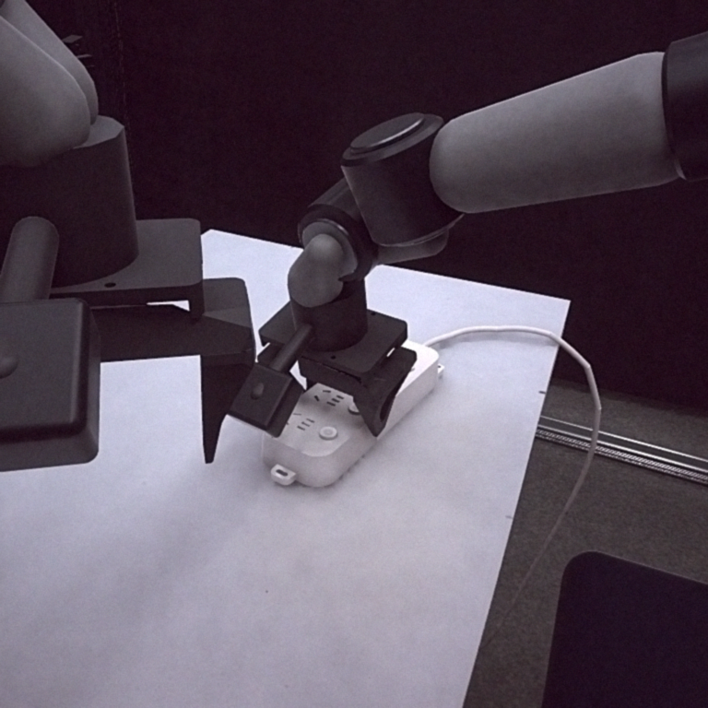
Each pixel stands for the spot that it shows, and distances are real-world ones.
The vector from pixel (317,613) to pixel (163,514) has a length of 0.14 m.
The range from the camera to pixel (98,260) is 0.24 m.
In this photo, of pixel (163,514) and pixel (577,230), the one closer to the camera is pixel (163,514).
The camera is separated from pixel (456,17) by 1.58 m.
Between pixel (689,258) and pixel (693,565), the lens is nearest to pixel (693,565).
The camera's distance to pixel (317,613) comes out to 0.45 m.
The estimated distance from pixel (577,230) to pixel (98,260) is 1.62 m.
